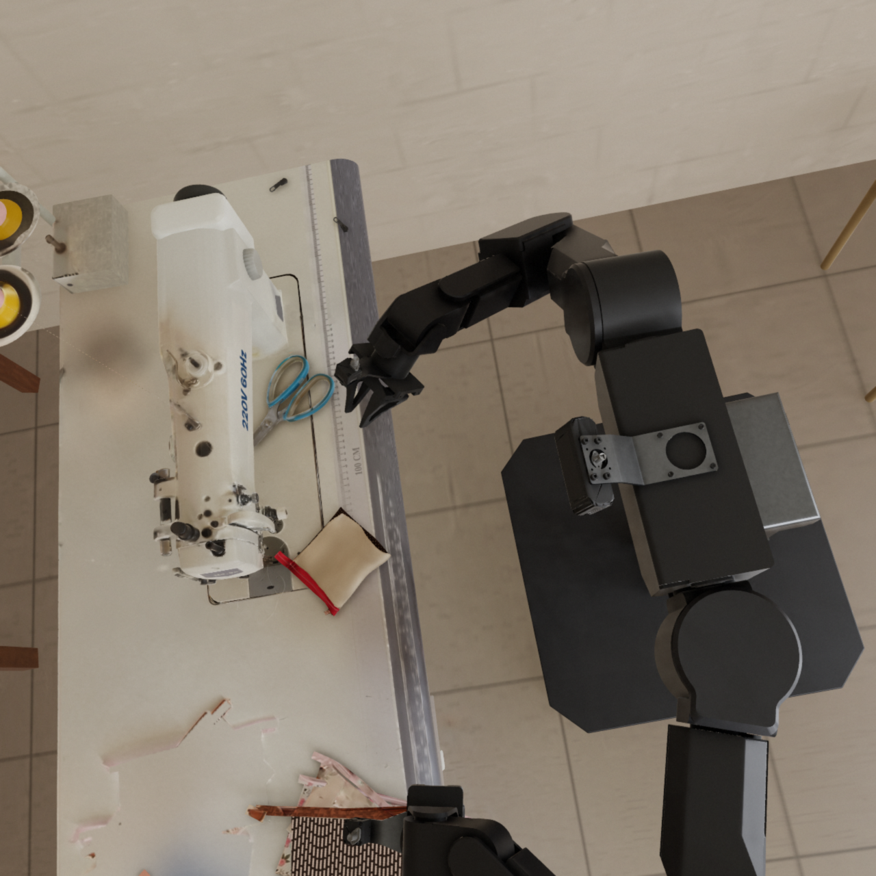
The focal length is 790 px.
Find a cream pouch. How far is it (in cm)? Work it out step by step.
Location: (335, 556)
Edge pixels: (305, 585), (365, 529)
Apparent span = sqrt((365 - 305)^2 + (585 - 529)^2) = 82 px
Physical span ≈ 11.8 cm
Depth = focal length * physical span / apparent span = 790 * 11.8 / 82 = 113.7 cm
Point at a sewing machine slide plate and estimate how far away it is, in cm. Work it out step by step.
Location: (263, 584)
Edge pixels: (248, 583), (291, 577)
Apparent span = sqrt((291 - 248)^2 + (583 - 577)^2) = 43 px
Physical span ≈ 6.5 cm
Depth = focal length * physical span / apparent span = 790 * 6.5 / 43 = 119.4 cm
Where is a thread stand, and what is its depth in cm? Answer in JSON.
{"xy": [13, 274], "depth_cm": 115.3}
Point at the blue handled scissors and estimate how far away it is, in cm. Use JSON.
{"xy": [274, 414], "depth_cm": 123.0}
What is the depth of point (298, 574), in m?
1.153
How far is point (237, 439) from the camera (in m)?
1.014
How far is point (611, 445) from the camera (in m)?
0.787
